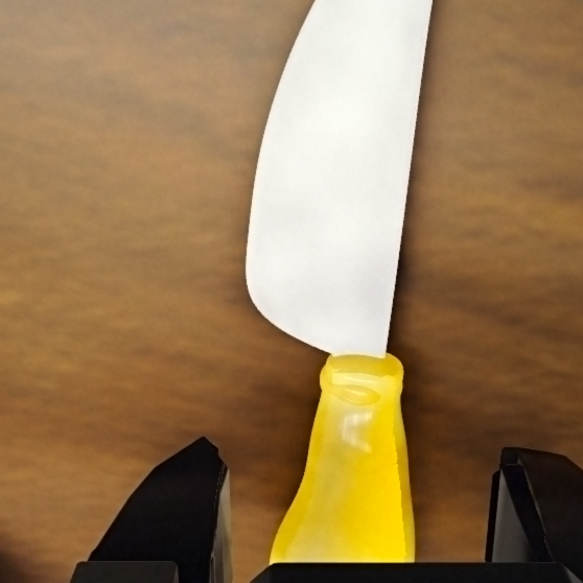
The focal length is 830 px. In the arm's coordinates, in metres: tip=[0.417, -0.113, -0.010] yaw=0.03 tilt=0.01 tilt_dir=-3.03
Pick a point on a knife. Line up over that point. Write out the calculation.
Knife: at (364, 35)
Going straight down, the gripper lands at: (355, 480)
Gap right in the image ≈ 0.000 m
Gap up in the image ≈ 0.072 m
Image right, in the arm's axes = (cos(yaw), sin(yaw)) = (cos(0.03), sin(0.03)) = (1.000, 0.030)
Image up, in the arm's axes = (-sin(yaw), cos(yaw)) = (-0.030, 1.000)
Move = gap right · image right + gap up · image up = 0.000 · (1.000, 0.030) + 0.072 · (-0.030, 1.000) = (-0.002, 0.072) m
Goal = tip + move = (0.417, -0.113) + (-0.002, 0.072) = (0.415, -0.041) m
Length of the move = √((-0.002)² + 0.072²) = 0.072 m
Lined up before moving (within 0.02 m)? 0.072 ≥ 0.02, so no
